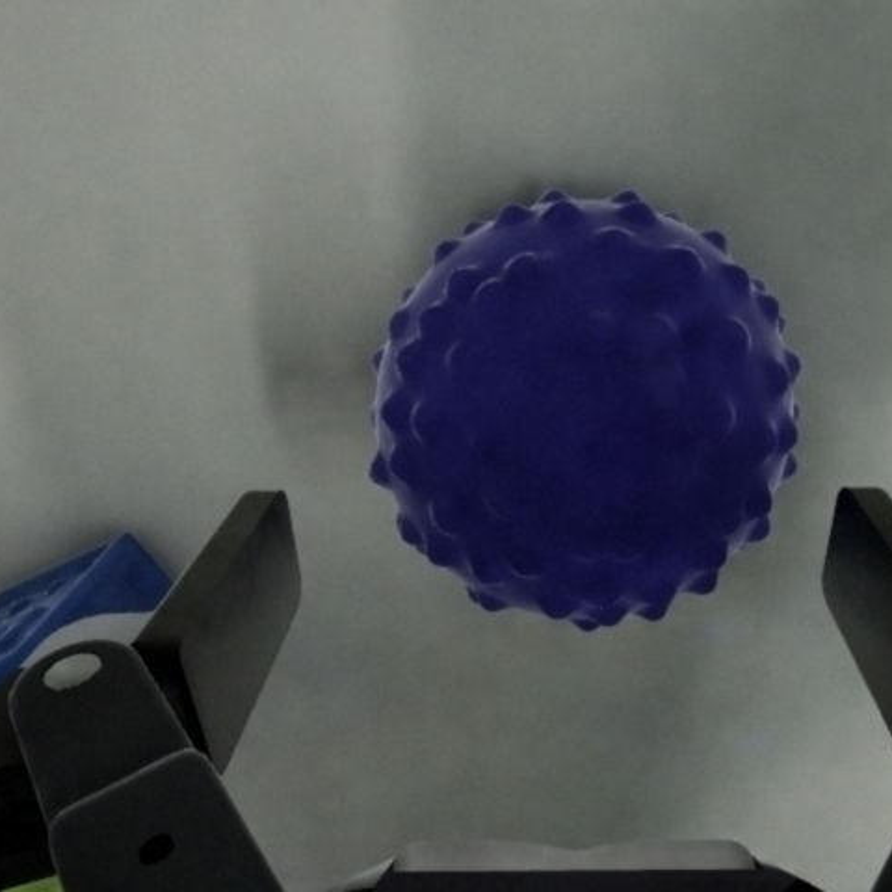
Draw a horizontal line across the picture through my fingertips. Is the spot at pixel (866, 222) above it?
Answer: yes
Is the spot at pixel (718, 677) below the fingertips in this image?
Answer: yes
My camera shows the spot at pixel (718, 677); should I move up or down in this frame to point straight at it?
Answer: down
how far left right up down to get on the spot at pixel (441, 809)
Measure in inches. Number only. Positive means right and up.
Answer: (-1.7, -6.7)
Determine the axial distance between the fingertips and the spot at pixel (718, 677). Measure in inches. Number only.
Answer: 2.8
